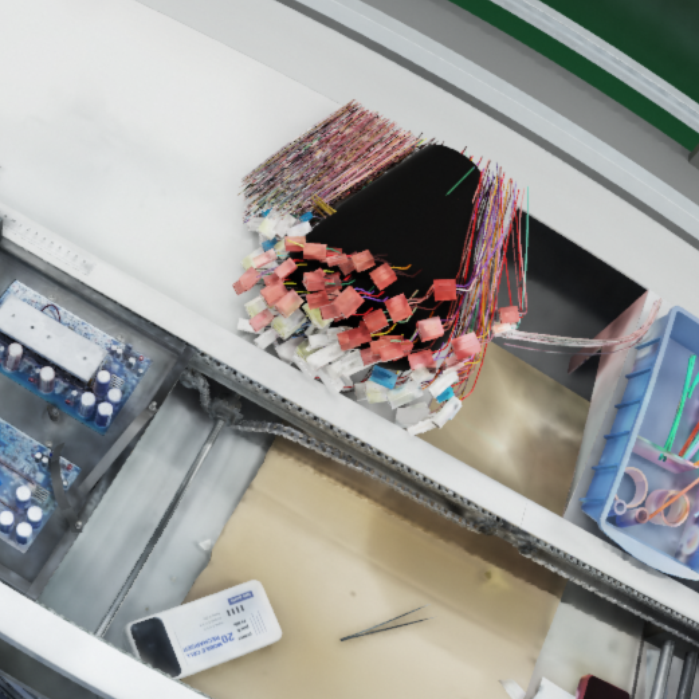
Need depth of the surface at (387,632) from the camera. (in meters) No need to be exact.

~0.85 m.

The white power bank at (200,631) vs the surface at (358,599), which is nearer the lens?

The white power bank at (200,631).

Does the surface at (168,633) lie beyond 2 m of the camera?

No.

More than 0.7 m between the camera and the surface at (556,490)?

Yes.

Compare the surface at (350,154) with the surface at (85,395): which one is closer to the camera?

The surface at (85,395).

